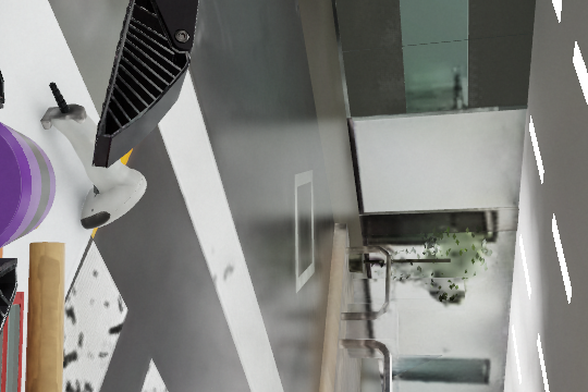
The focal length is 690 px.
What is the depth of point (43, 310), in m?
0.362
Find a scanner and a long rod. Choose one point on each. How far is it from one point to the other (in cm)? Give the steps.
Scanner: pixel (122, 183), depth ≈ 82.2 cm
Long rod: pixel (50, 285), depth ≈ 36.6 cm
Difference in the image plane ≈ 7.4 cm
Depth difference = 82.2 - 36.6 = 45.6 cm
Distance = √(difference in the image plane² + depth difference²) = √(7.4² + 45.6²) = 46.2 cm
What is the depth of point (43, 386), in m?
0.358
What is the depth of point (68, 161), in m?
0.833
